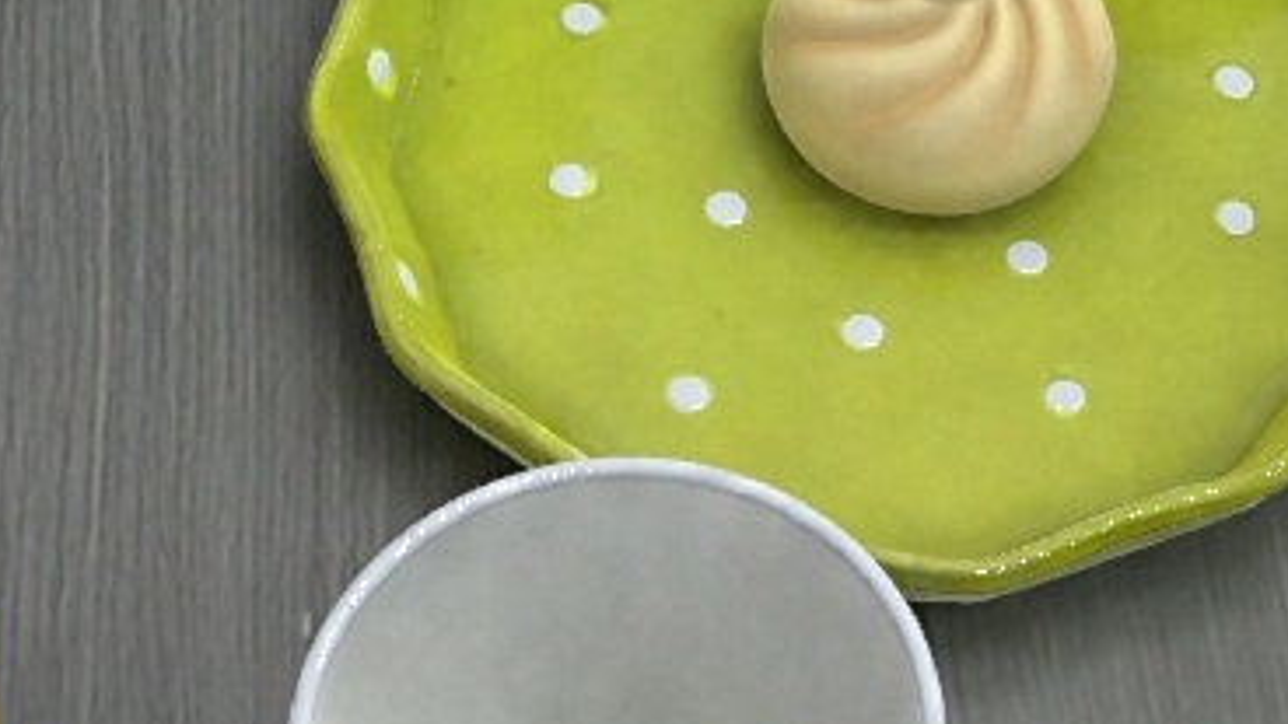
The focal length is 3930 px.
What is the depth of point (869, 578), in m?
0.51
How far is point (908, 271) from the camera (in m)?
0.66
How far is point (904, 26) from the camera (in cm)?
65.3
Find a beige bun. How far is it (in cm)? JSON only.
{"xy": [1013, 47], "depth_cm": 65.4}
